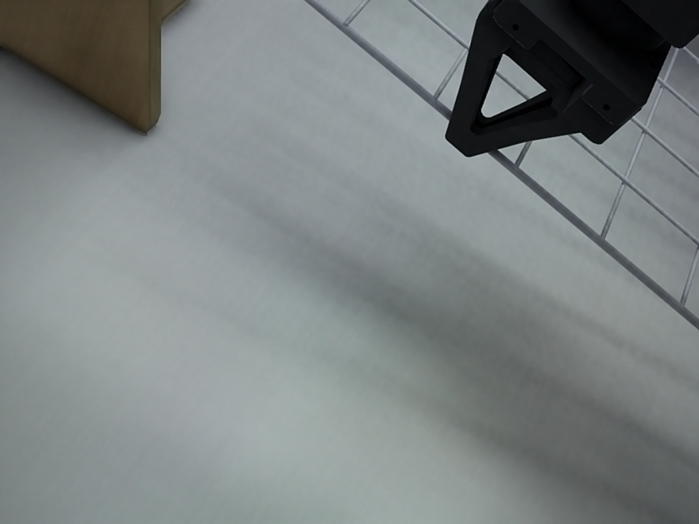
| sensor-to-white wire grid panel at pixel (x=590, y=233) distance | 55.9 centimeters |
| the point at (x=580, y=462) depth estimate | 58.0 centimeters |
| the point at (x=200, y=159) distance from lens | 61.7 centimeters |
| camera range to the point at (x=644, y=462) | 59.5 centimeters |
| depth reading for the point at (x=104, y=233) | 56.4 centimeters |
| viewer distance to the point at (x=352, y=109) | 68.8 centimeters |
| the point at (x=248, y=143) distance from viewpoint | 63.8 centimeters |
